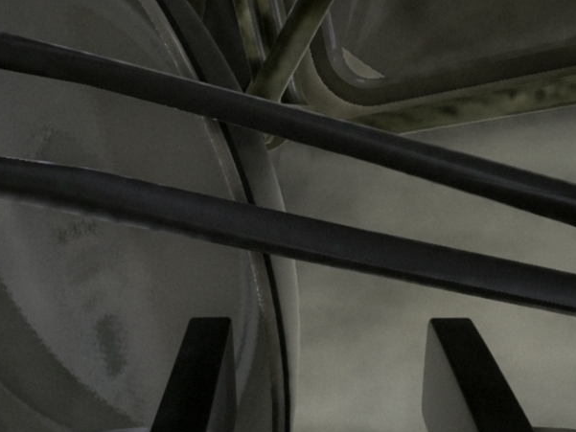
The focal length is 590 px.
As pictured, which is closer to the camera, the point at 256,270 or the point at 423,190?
the point at 256,270

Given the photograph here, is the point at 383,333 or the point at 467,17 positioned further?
the point at 383,333

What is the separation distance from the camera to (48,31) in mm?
150

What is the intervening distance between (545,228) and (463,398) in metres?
0.079

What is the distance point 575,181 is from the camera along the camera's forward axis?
141 mm

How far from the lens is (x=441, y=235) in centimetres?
16.1

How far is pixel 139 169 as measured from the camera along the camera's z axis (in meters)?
0.148

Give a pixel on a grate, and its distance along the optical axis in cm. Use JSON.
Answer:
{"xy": [441, 112], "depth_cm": 14.0}

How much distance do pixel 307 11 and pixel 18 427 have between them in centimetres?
17.3

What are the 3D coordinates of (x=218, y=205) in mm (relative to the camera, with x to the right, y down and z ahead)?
(-8, -1, 69)

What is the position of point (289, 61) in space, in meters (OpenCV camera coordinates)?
(0.000, -0.032, 0.123)

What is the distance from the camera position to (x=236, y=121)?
65mm

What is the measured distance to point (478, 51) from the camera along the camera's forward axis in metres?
0.148

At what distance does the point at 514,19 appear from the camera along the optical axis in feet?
0.476

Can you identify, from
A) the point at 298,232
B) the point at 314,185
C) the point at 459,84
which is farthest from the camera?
the point at 314,185

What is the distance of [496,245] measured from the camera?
0.509ft

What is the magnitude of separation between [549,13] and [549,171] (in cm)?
3.8

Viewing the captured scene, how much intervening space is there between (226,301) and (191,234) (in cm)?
8.0
